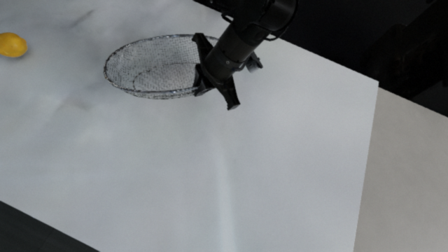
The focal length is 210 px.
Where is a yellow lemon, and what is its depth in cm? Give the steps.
Pixel: (19, 45)
Edges: (13, 33), (13, 57)
Span in the image = 57 - 33 = 24 px
Actual span ≈ 5.9 cm
Depth = focal length × actual span / span in the image = 210 × 5.9 / 24 = 51.6 cm
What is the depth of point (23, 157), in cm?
46.5
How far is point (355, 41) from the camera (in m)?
1.818
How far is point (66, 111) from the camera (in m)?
0.516
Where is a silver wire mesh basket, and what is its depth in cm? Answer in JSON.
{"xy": [141, 41], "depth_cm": 52.7}
